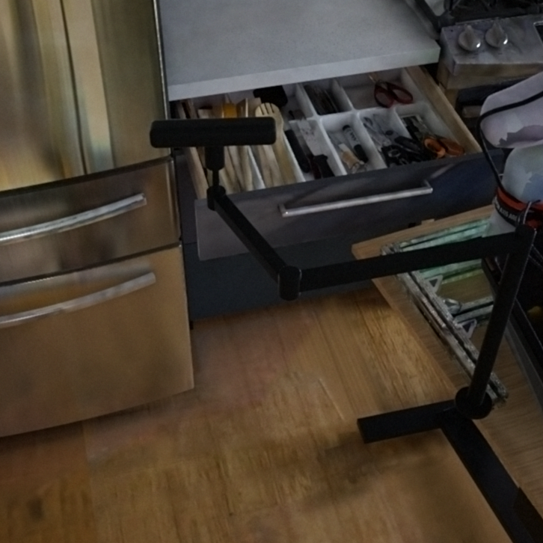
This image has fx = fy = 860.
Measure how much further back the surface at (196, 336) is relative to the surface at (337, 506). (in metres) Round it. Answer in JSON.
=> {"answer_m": 0.4}
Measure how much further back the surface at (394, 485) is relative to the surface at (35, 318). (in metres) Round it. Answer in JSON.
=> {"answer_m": 0.3}
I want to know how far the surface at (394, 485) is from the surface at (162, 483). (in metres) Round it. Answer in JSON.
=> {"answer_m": 0.6}
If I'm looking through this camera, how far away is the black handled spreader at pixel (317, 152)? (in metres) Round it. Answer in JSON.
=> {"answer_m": 2.0}
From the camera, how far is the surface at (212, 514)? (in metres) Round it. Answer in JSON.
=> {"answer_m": 2.2}
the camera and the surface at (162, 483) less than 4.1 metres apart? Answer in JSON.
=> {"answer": true}
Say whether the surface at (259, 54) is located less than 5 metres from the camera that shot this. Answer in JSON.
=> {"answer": true}
